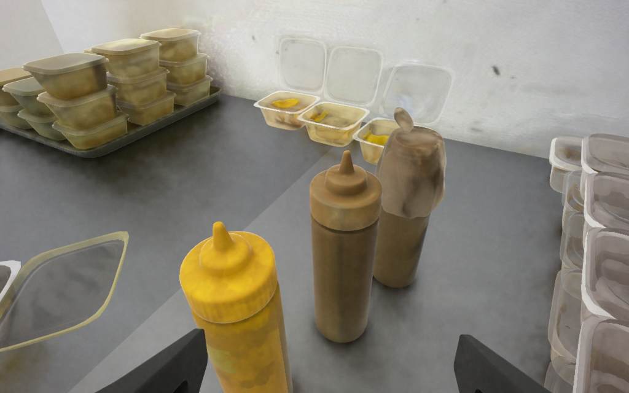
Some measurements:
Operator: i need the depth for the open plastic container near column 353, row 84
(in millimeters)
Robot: 724
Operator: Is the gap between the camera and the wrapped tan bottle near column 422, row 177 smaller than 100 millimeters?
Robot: No
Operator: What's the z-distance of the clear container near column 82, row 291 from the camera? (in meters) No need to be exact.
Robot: 0.33
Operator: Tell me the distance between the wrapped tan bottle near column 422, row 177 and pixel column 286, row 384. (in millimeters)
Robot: 210
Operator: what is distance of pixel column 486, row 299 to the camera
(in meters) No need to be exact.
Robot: 0.38
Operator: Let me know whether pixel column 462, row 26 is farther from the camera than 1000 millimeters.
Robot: No
